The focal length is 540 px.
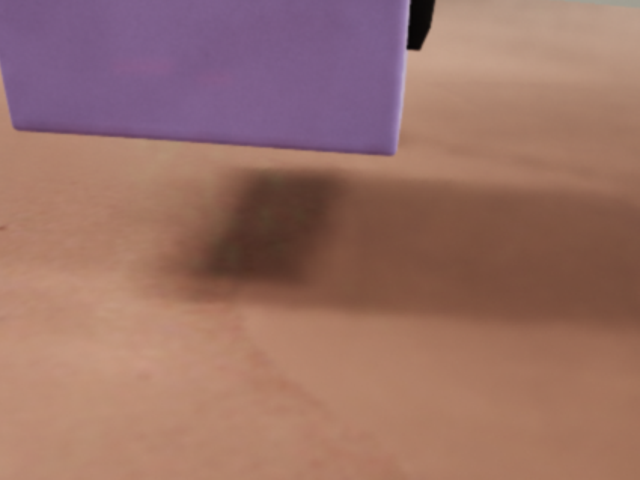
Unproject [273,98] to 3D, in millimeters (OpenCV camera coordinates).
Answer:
(-6, -22, 82)

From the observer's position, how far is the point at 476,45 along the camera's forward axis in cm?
33.7

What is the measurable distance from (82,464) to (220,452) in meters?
0.02

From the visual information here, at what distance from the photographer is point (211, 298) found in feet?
0.35

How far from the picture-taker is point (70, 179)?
0.15 m

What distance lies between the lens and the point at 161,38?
0.08 meters

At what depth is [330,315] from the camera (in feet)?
0.33

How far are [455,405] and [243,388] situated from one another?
0.105 ft

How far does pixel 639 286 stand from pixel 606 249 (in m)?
0.01

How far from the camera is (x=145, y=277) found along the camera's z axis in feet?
0.37

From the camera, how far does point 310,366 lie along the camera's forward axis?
0.293ft

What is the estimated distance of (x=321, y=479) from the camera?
0.237 ft

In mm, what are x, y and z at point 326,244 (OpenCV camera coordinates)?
(3, 1, 122)

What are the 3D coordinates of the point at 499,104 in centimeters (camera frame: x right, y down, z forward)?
(7.9, -5.9, 21.9)

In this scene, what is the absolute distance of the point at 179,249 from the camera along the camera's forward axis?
12.1cm
